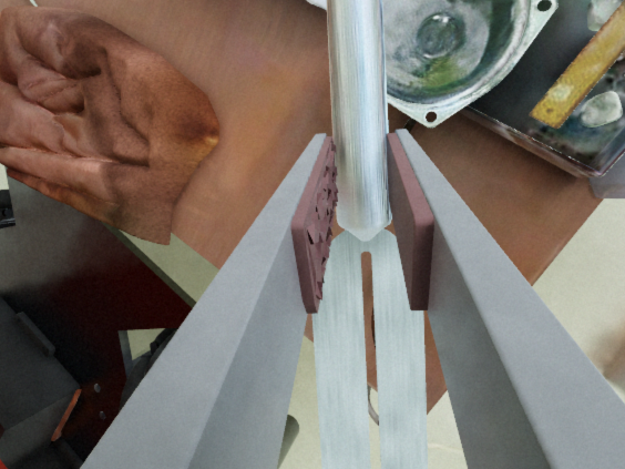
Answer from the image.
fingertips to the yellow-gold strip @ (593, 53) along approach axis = 6.7 cm
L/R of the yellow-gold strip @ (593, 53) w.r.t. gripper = right
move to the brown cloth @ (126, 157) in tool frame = left 16.8 cm, down 3.5 cm and forward 10.7 cm
